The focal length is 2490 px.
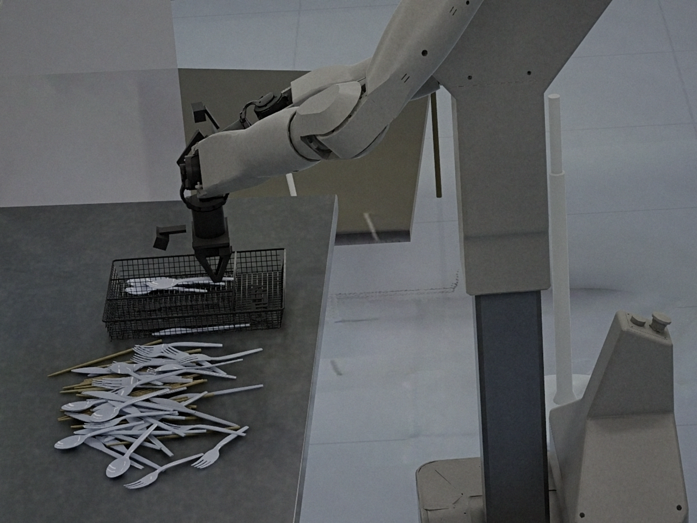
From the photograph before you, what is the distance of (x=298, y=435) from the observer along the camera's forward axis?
13.405 ft

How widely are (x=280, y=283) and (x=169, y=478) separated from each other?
72.1cm

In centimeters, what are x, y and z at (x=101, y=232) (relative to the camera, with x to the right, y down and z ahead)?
(-48.6, -5.7, 488.5)

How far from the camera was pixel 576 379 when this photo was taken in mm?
5795

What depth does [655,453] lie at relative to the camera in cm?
468.0

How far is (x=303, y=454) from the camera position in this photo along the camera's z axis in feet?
13.23

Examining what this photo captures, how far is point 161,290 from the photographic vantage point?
15.171 feet

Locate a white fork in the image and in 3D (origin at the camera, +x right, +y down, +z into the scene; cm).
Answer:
(152, 478), at (-31.4, 34.7, 398.2)

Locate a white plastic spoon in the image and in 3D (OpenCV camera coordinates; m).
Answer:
(121, 468), at (-0.367, 0.335, 4.020)

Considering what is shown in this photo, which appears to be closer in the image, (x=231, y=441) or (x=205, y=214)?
(x=231, y=441)

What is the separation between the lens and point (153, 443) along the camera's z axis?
4.09 meters

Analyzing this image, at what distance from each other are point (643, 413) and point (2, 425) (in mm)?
1261

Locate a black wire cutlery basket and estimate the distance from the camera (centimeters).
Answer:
(263, 312), 449.7 centimeters

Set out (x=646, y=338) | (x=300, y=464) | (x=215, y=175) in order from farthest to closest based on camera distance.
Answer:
(x=646, y=338), (x=215, y=175), (x=300, y=464)

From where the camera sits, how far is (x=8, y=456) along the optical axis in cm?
409.0

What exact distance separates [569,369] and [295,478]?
1782 mm

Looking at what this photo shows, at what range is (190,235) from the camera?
4.84 meters

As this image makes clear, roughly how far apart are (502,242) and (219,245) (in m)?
0.52

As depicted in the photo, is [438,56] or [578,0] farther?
[578,0]

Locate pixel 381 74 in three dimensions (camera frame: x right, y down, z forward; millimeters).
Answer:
(54, -300, 3994)
